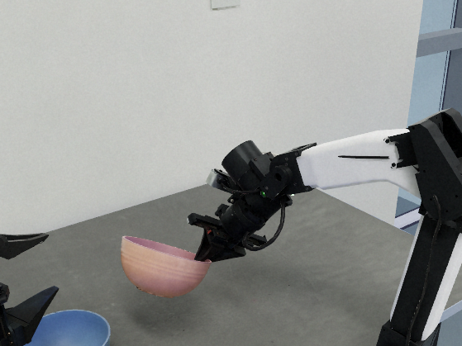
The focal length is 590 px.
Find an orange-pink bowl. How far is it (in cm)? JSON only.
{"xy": [158, 279], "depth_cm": 89.1}
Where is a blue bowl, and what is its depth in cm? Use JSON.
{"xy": [62, 334], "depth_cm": 100.7}
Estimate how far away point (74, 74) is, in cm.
128.2
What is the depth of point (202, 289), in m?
1.182
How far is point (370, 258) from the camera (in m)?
1.288
